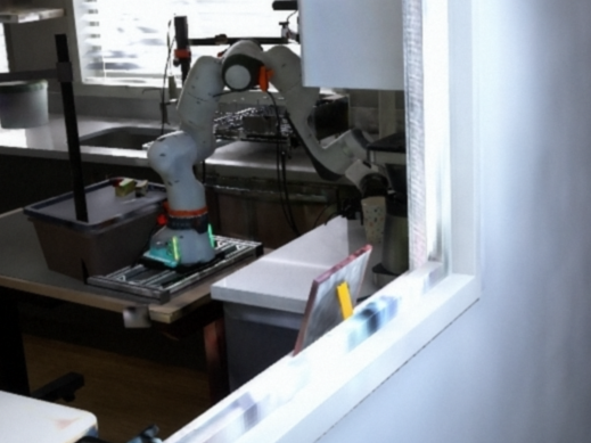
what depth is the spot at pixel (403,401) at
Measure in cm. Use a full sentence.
From the lens, the spot at pixel (403,401) is about 171 centimeters away.
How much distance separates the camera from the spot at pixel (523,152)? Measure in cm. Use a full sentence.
From where the picture was taken, the spot at pixel (523,152) is about 210 centimeters away.
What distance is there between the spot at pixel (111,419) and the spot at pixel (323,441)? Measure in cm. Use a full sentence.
Going straight from the spot at pixel (111,419) to the spot at pixel (323,441) covers 259 centimeters.
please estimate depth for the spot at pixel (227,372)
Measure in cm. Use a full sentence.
The camera depth at the spot at pixel (227,372) is 317 centimeters.
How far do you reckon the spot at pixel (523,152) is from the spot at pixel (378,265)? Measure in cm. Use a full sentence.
A string stretched from the spot at pixel (523,152) to the spot at pixel (378,265) would measure 55 centimeters.
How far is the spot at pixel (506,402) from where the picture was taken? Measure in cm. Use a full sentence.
In camera coordinates, the spot at pixel (506,402) has a depth of 216 centimeters.
